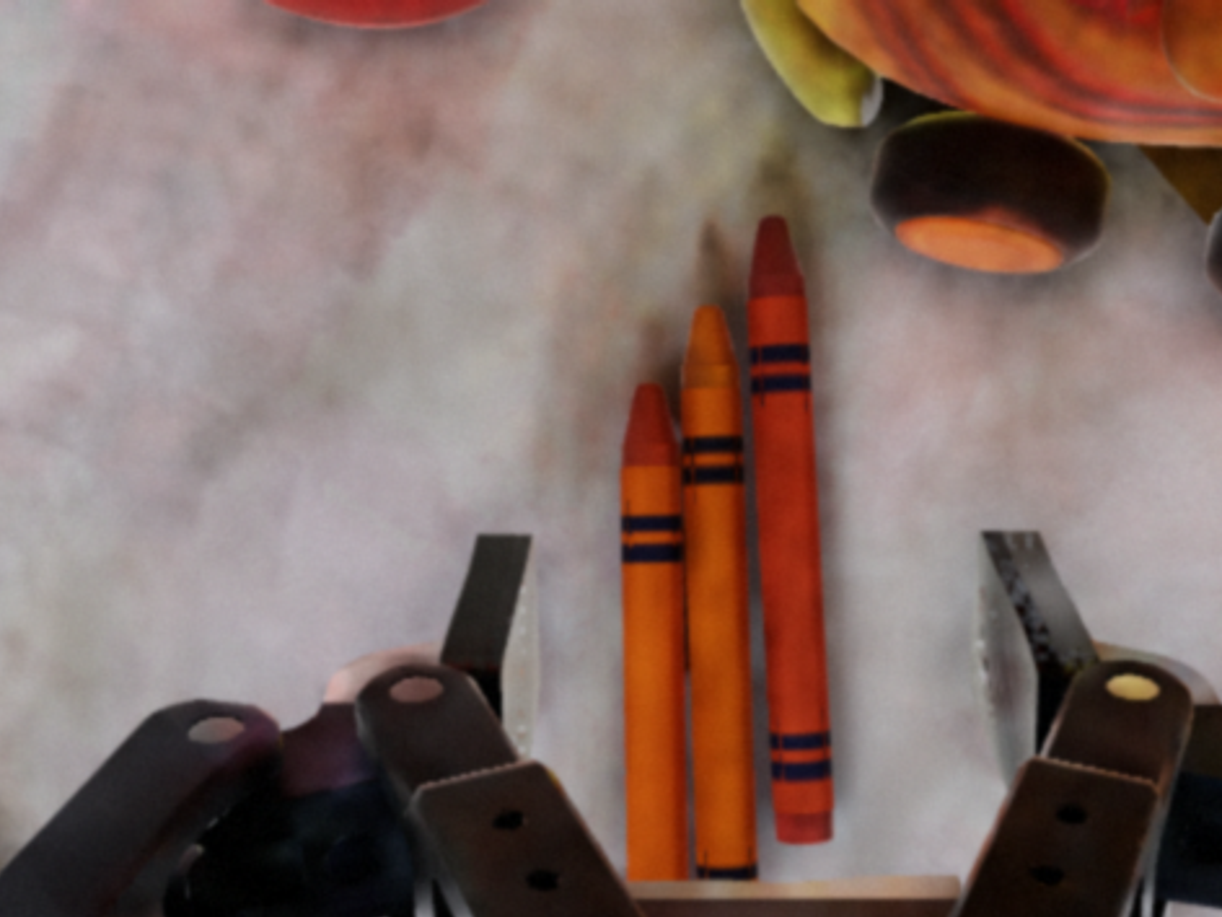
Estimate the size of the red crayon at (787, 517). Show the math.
True size ~ 8.0 cm
Endpoints: (772, 215), (805, 843)
Apparent size = sqrt((805 - 772)**2 + (843 - 215)**2) = 629 px
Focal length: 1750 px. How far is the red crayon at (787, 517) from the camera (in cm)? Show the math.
Depth = focal length * true size / apparent size = 1750 * 8.0 / 629 = 22.3 cm
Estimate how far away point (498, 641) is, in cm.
18.3
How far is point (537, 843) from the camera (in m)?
0.139
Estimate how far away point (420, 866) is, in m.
0.148
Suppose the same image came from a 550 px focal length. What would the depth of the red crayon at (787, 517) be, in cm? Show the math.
Depth = focal length * true size / apparent size = 550 * 8.0 / 629 = 7.0 cm
